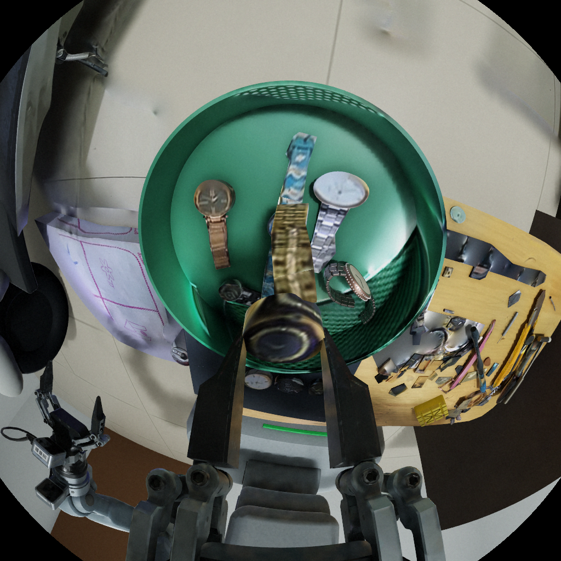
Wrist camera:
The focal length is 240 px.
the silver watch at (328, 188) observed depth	17.7cm
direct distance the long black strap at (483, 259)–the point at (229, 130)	29.8cm
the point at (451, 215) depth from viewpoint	18.6cm
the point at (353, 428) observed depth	6.1cm
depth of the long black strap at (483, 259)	19.9cm
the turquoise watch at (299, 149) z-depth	17.6cm
